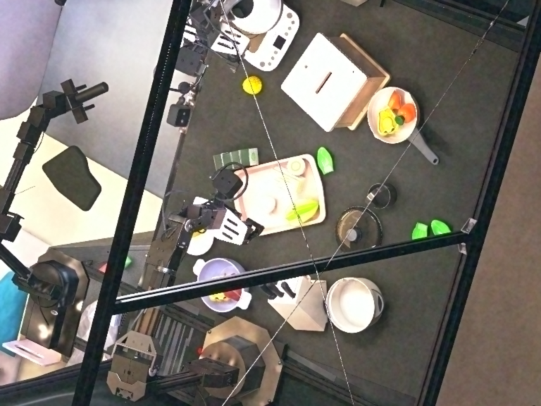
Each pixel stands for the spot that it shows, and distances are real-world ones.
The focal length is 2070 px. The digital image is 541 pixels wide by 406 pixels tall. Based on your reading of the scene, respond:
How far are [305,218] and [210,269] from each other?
0.28 meters

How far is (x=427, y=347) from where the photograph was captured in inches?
170.56

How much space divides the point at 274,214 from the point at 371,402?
1.504ft

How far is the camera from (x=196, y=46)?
4010mm

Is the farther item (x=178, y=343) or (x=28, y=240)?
(x=28, y=240)

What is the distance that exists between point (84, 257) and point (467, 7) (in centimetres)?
129.5

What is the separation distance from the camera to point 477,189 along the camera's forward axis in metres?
4.24

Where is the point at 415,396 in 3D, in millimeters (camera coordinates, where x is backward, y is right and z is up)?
(-4356, 304, -407)

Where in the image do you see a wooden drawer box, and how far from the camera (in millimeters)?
(311,77), 4300 millimeters

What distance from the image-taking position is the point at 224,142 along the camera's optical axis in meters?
4.56

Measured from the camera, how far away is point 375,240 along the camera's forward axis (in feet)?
14.31

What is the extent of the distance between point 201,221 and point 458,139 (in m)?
0.55

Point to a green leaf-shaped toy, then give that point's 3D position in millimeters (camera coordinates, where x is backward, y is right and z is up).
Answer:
(325, 162), at (-4424, 117, 86)

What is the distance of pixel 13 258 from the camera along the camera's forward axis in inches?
180.64

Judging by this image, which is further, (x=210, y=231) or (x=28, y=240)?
(x=28, y=240)

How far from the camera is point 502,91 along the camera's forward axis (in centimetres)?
419.6

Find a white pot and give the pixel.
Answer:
(361, 305)

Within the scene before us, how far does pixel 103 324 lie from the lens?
3165 millimetres

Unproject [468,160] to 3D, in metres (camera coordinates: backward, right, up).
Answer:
(-4.249, 0.405, 0.087)

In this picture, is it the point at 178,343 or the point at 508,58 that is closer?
the point at 508,58
